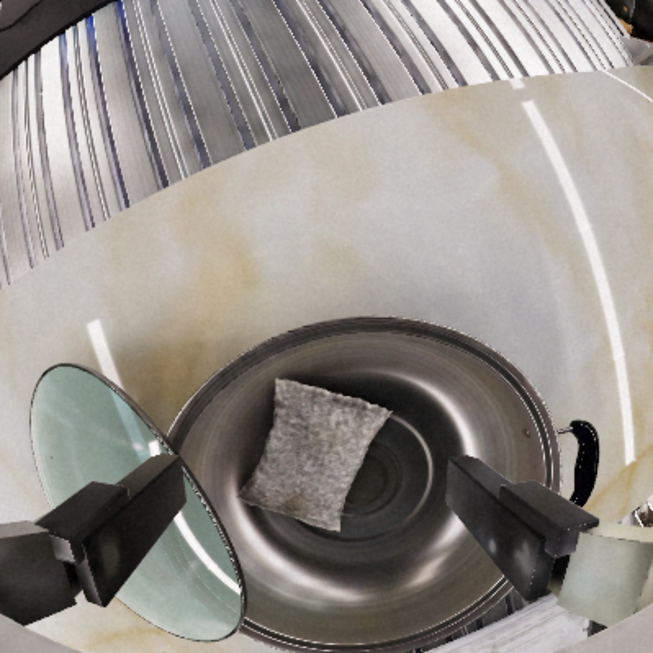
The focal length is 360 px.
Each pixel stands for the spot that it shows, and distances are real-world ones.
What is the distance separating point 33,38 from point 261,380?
1.660 ft

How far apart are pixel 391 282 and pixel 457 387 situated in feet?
0.309

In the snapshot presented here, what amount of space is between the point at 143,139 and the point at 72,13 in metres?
0.252

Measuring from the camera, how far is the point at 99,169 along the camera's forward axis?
266 millimetres

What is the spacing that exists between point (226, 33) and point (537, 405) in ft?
1.330

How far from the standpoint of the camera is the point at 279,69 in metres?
0.262

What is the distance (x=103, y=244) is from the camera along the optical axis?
10.58 inches

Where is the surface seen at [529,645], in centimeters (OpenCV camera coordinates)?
(26.9, 42.0, 29.5)

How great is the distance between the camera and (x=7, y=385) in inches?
10.84

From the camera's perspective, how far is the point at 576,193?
0.270m

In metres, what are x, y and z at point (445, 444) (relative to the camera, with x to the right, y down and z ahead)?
(0.098, 0.097, 0.279)

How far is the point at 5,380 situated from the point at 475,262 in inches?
18.41

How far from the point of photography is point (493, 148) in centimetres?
26.7

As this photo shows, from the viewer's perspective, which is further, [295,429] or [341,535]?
[341,535]

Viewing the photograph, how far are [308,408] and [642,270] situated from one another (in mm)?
359

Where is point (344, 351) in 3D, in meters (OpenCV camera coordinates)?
(0.013, 0.017, 0.257)

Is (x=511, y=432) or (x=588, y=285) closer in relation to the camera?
(x=511, y=432)

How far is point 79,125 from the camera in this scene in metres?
0.262

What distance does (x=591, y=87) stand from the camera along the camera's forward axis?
262 millimetres

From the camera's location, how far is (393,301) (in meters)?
0.274
